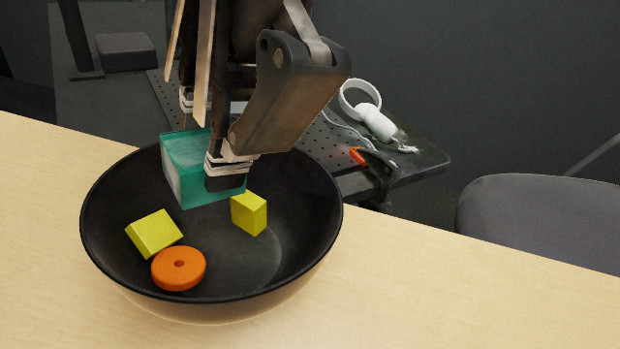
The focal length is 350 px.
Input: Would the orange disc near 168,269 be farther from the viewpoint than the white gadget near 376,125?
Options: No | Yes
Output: No
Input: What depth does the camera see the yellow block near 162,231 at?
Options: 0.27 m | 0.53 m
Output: 0.27 m
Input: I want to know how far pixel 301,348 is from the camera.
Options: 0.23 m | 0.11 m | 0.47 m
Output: 0.23 m
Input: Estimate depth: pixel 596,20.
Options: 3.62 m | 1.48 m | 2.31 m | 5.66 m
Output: 1.48 m
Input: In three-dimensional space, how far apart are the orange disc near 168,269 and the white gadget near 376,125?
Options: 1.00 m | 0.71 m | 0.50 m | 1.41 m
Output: 0.50 m
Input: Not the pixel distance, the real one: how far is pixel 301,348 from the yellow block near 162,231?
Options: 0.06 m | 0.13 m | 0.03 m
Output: 0.13 m
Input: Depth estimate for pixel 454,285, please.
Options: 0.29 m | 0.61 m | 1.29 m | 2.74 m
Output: 0.29 m
